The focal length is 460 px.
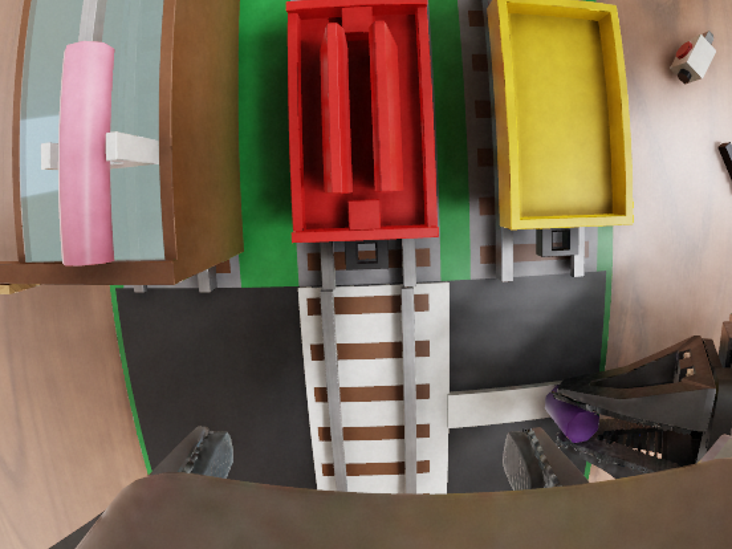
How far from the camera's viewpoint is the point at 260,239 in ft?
0.728

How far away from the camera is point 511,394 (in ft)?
0.751

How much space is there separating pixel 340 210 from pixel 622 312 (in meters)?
0.170

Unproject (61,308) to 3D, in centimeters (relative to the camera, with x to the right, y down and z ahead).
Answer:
(-18.6, 2.5, 23.8)

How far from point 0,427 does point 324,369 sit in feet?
0.875

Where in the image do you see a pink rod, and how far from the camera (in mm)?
(84, 100), 108 mm

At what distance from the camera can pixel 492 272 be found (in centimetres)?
22.2

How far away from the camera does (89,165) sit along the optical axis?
112 mm

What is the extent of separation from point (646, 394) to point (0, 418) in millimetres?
408

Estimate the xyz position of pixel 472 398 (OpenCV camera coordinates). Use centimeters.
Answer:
(5.5, 6.5, 23.0)

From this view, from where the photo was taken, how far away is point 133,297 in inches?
9.03

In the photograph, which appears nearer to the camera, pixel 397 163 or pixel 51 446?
pixel 397 163

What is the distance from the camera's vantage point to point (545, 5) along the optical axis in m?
0.153

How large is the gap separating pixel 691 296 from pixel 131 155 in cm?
29.1

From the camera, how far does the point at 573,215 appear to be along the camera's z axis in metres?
0.179

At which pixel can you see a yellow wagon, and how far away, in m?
[569, 108], 0.172 m

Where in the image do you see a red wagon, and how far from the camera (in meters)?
[366, 85], 0.172 meters

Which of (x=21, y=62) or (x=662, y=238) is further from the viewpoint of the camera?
(x=662, y=238)

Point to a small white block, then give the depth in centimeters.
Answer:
(686,66), 19.0 centimeters

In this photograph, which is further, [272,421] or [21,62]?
[272,421]

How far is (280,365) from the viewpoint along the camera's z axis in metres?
0.234
